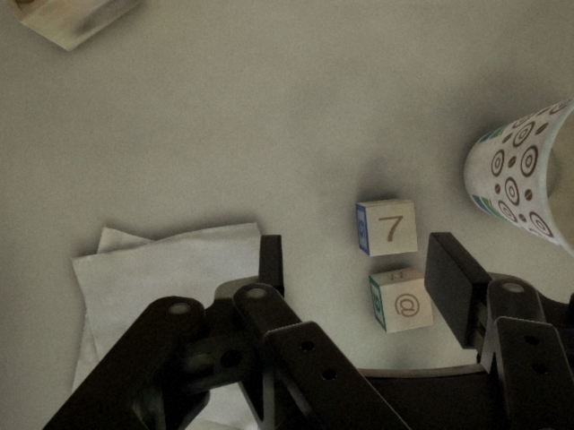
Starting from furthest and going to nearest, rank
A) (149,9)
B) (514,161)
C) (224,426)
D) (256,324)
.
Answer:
(224,426)
(149,9)
(514,161)
(256,324)

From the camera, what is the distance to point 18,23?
0.299m

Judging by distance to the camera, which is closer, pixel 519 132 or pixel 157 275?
pixel 519 132

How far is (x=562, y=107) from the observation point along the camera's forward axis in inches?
8.66

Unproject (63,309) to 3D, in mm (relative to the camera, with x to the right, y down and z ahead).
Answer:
(-145, 61, 317)

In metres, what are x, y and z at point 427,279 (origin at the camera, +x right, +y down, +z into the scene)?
(0.049, 0.022, 0.170)

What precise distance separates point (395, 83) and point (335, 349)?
0.253m

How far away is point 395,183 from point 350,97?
0.207 ft

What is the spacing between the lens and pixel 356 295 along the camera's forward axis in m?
0.326

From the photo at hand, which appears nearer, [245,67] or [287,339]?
[287,339]

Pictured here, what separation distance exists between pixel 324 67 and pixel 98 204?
168 mm

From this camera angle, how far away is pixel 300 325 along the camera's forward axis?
0.334ft

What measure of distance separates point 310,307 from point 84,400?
245 millimetres

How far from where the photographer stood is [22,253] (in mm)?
312

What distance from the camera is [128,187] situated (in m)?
0.312

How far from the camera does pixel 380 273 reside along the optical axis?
0.323m

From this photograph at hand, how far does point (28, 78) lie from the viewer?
0.992 ft

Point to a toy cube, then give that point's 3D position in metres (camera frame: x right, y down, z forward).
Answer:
(381,233), at (0.056, 0.011, 0.292)
